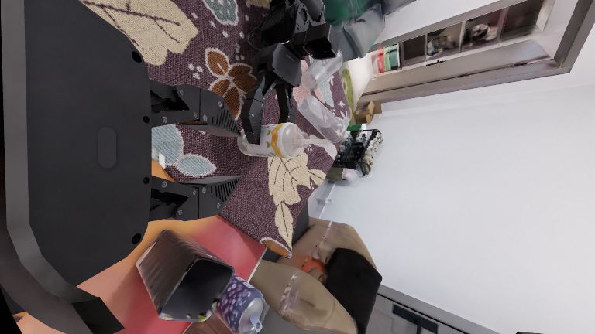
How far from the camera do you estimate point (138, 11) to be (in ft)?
0.79

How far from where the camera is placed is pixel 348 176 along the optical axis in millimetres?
2004

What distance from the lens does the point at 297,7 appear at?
31.6cm

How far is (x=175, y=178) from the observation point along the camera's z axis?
281 millimetres

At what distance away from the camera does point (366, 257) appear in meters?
0.89

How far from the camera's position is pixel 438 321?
1.09 m

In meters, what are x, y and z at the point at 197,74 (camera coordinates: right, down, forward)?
(-0.173, -0.160, 0.304)

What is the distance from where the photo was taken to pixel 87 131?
51 millimetres

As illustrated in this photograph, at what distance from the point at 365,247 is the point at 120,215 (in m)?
1.06

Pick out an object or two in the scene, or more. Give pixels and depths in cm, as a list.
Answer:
- black cutlery holder [183,276]: 19.2 cm
- clear plastic cup [320,112]: 51.8 cm

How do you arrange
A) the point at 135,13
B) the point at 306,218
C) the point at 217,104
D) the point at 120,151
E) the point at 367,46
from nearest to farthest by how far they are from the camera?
the point at 120,151 < the point at 217,104 < the point at 135,13 < the point at 306,218 < the point at 367,46

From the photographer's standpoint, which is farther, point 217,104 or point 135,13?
point 135,13

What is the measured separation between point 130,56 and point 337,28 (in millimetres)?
1962

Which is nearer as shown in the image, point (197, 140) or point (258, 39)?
point (197, 140)

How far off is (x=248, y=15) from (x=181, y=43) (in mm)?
182

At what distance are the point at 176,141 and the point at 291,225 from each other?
335 millimetres

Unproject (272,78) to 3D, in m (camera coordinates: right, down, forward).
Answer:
(-0.047, -0.167, 0.331)

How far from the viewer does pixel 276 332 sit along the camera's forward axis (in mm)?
1386
